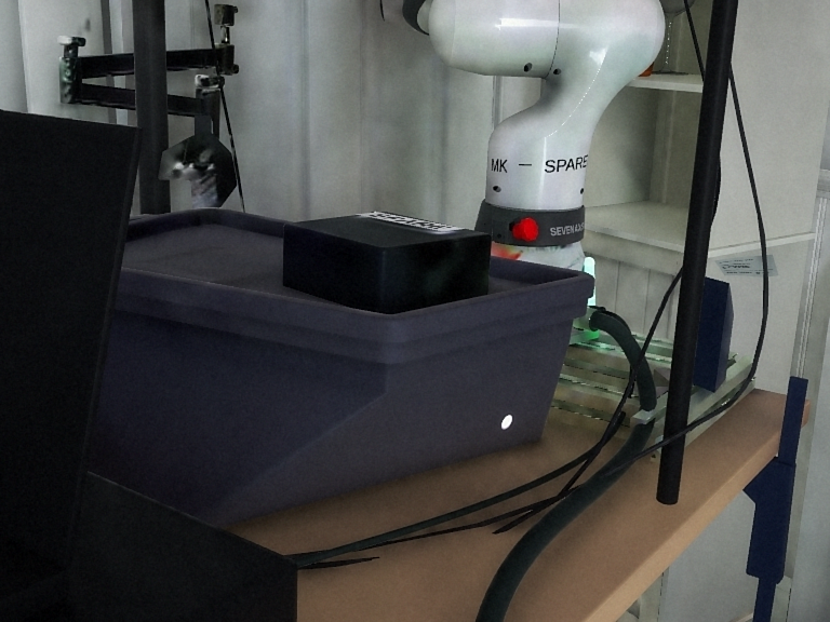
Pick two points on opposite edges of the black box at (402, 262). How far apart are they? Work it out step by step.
Real size ≈ 17.2 cm
Edge pixels: (283, 262), (490, 262)
Size in pixels = 490 - 283 = 207 px
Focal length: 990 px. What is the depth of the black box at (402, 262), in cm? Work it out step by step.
Depth = focal length × real size / size in pixels = 990 × 17.2 / 207 = 82.3 cm
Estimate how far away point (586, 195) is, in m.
1.888
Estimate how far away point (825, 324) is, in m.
1.768
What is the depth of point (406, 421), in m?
0.783
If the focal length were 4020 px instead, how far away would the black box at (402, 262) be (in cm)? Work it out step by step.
Depth = focal length × real size / size in pixels = 4020 × 17.2 / 207 = 334.0 cm
